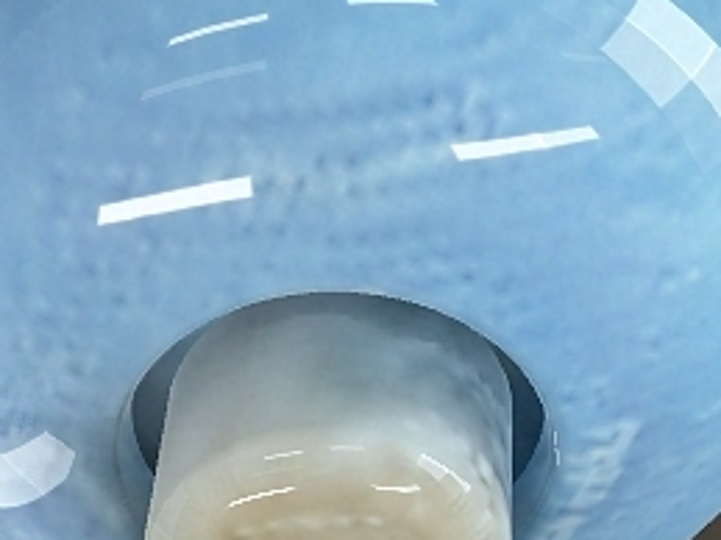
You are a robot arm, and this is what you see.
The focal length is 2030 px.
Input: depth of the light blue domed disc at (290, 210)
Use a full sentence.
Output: Relative to the camera, the light blue domed disc at (290, 210) sits at a depth of 0.098 meters.
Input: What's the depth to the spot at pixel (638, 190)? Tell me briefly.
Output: The depth of the spot at pixel (638, 190) is 0.101 meters.
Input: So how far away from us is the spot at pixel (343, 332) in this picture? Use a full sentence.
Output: From the look of it, the spot at pixel (343, 332) is 0.101 meters from the camera.
